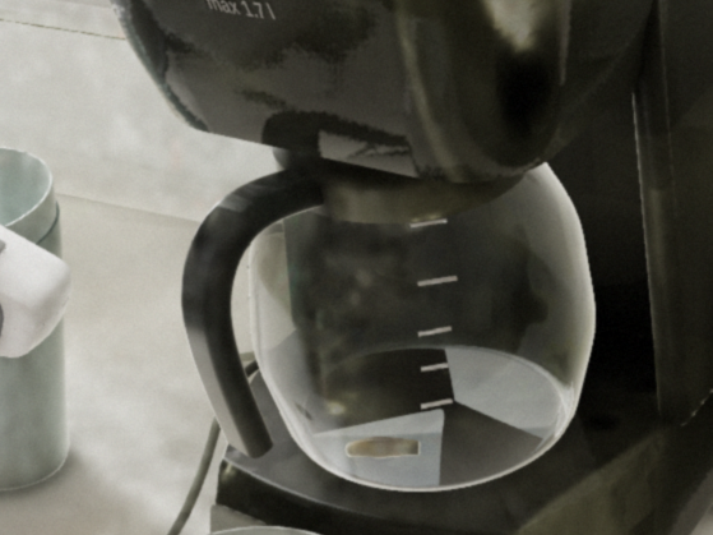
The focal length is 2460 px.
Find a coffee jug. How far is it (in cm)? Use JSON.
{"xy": [404, 341], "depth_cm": 95.4}
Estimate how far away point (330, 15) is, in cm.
86.2
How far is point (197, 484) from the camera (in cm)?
108.7
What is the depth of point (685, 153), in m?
0.98
